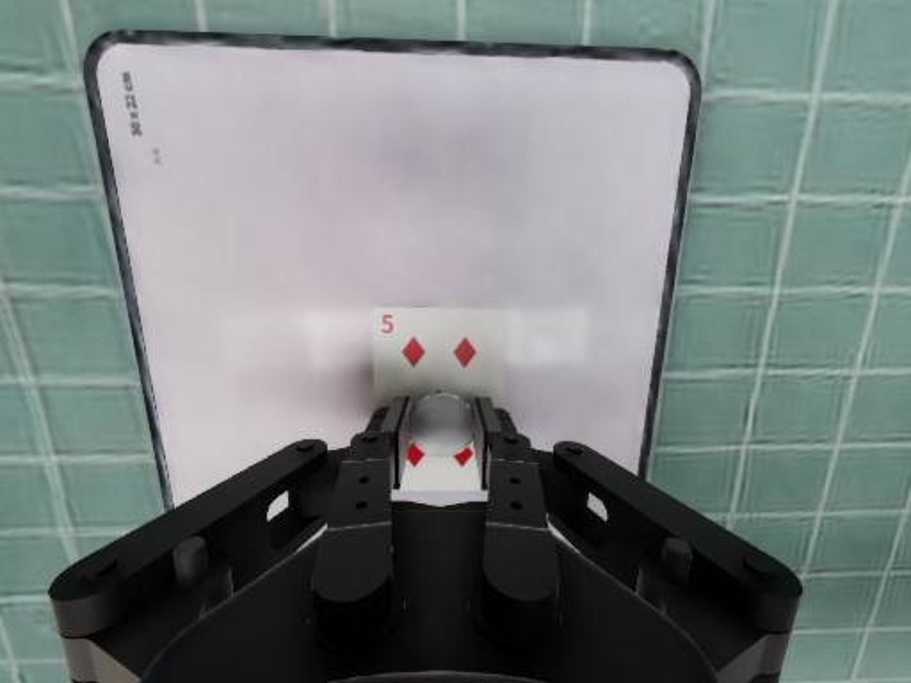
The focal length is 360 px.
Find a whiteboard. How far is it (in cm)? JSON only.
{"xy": [509, 148], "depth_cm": 13.9}
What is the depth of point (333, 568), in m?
0.055
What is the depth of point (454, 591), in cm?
6.2
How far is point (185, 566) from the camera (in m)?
0.067
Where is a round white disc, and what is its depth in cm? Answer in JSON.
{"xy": [443, 411], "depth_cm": 14.8}
